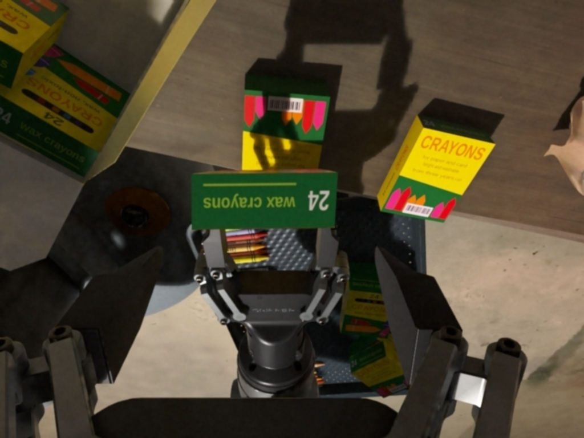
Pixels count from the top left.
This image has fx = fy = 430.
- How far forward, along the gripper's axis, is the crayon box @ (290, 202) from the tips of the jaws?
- The gripper's remaining advance to be level with the crayon box @ (290, 202) is 0.030 metres.
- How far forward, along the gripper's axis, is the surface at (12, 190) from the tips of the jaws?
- The gripper's remaining advance to be level with the surface at (12, 190) is 0.122 metres.
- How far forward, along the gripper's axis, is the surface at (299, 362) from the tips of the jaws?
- The gripper's remaining advance to be level with the surface at (299, 362) is 0.137 metres.
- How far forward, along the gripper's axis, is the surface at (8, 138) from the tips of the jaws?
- The gripper's remaining advance to be level with the surface at (8, 138) is 0.131 metres.
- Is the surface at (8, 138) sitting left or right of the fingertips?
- Compared with the jaws, the surface at (8, 138) is off to the left.
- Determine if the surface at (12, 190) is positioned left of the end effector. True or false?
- True
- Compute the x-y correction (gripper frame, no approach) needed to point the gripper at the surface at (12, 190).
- To center the surface at (12, 190) on the tool axis, the gripper moves 0.185 metres left and 0.023 metres down.
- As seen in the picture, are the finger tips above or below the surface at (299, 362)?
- In the picture, the finger tips are above the surface at (299, 362).
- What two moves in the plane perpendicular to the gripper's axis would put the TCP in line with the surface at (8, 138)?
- To line the gripper up with the surface at (8, 138) in its own frame, it should move 0.183 metres left and 0.011 metres up.
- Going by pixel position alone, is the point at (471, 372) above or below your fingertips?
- In the photo, the point at (471, 372) is below the fingertips.
